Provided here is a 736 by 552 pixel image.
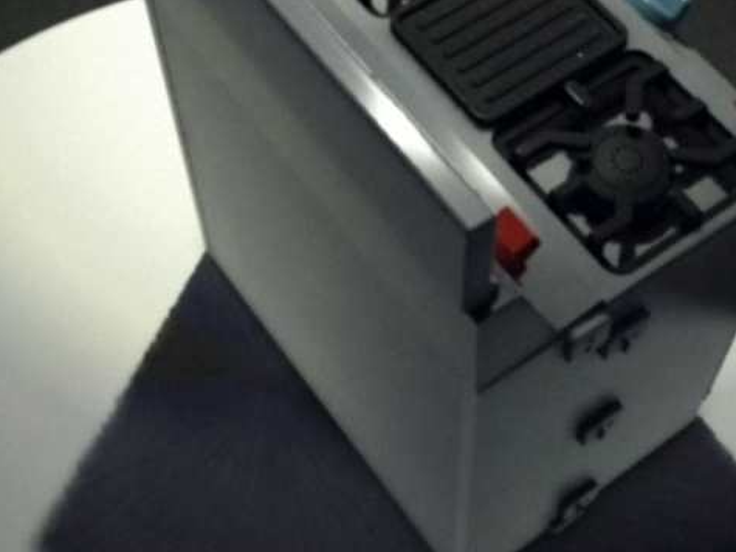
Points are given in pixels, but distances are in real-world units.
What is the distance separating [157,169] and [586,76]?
0.53 m

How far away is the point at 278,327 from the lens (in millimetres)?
1099

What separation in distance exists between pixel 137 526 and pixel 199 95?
361 mm

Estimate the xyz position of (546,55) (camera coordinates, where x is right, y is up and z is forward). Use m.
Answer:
(0.111, 0.137, 0.819)

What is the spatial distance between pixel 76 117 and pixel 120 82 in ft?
0.18

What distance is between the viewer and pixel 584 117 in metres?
0.84

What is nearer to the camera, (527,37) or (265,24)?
(265,24)

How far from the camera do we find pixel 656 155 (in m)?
0.79

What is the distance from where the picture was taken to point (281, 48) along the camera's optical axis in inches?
26.45

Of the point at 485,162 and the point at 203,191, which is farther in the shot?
the point at 203,191

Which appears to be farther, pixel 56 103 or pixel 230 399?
pixel 56 103

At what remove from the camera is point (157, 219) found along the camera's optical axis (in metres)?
1.20

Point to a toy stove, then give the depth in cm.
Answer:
(495,279), 65.3 cm

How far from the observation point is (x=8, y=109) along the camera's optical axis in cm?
126.5

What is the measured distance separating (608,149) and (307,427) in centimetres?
41.5

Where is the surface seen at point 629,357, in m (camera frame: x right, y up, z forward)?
(0.166, -0.052, 0.838)

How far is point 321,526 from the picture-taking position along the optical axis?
1.06 m

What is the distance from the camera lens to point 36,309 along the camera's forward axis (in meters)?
1.16
